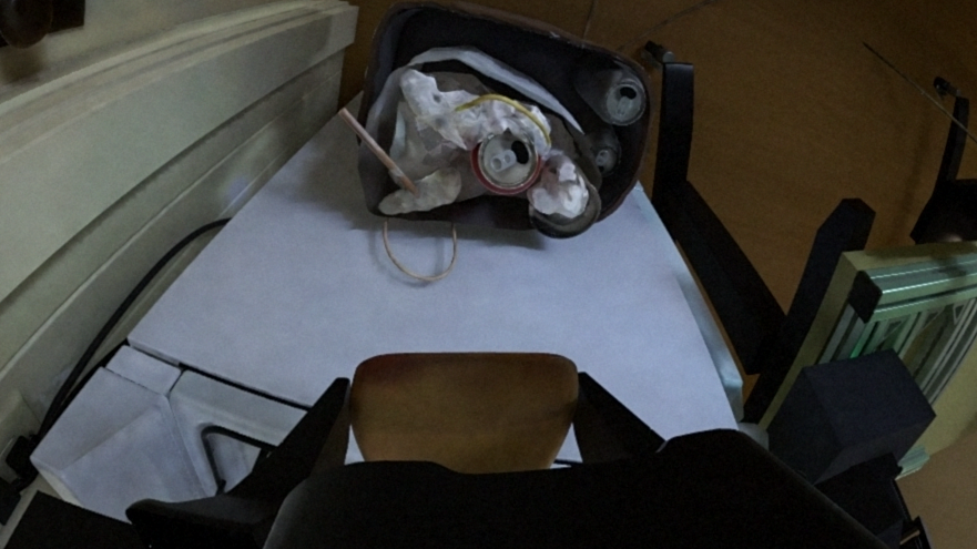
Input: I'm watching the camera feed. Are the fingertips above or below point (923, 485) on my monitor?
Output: above
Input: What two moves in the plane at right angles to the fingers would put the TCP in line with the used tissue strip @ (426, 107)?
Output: 0.6 cm left; 3.9 cm up
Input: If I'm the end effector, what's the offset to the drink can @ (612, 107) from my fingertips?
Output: 20.9 cm right; 2.0 cm up; 39.6 cm forward
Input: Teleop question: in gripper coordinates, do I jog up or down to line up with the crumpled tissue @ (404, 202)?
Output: down
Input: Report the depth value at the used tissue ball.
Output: 43.8 cm
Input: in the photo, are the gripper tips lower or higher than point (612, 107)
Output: lower
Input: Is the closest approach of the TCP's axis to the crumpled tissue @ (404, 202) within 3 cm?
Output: no
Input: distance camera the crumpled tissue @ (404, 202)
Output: 45.3 cm
